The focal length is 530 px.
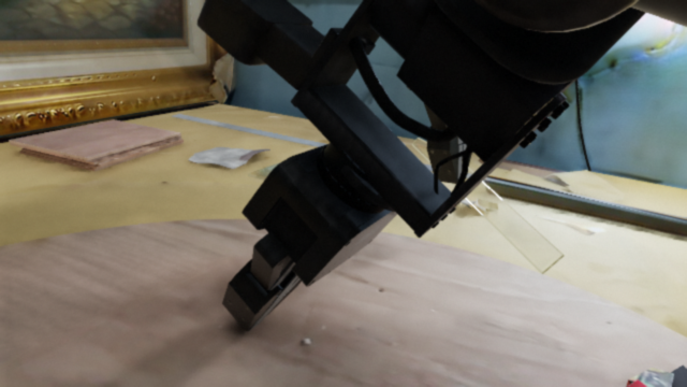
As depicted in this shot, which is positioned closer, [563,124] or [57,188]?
[57,188]

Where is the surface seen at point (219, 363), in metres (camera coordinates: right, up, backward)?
(-0.074, -0.102, -0.316)

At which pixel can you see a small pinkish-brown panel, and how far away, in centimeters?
(84, 144), 67.7 centimeters

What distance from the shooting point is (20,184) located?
576mm

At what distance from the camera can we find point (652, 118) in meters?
0.82

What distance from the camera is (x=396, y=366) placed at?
0.33 m

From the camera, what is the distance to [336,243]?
0.841 ft

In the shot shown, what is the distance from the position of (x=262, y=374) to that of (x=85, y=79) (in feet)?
2.36

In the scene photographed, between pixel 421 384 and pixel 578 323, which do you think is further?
pixel 578 323

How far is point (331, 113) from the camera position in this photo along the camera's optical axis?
10.36 inches

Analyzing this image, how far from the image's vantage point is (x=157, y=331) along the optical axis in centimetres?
34.0

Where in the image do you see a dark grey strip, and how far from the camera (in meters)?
[662, 225], 0.615 meters

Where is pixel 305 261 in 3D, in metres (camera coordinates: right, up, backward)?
(-0.019, -0.035, -0.268)

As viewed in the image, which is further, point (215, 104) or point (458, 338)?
point (215, 104)

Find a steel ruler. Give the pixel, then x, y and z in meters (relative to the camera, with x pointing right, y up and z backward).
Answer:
[288, 138], at (-0.093, 0.093, -0.885)

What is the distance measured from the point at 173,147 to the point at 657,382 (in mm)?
656

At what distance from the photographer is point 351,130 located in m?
0.26

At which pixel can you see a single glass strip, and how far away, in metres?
[483,203], 0.510 metres

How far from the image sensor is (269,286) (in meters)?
0.31

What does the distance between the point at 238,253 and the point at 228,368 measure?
0.509 feet

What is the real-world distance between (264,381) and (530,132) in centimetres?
20.1
